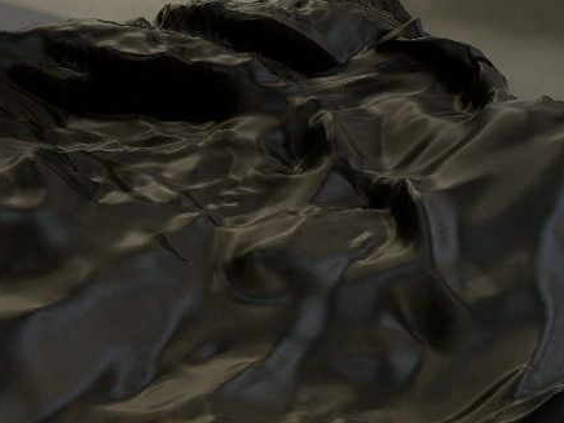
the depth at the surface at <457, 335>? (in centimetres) 43.7
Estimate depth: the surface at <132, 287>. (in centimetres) 45.3
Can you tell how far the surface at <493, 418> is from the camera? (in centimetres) 40.0
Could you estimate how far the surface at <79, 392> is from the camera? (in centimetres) 42.6
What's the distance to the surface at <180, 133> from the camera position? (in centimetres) 55.4
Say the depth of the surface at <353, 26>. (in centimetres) 59.0
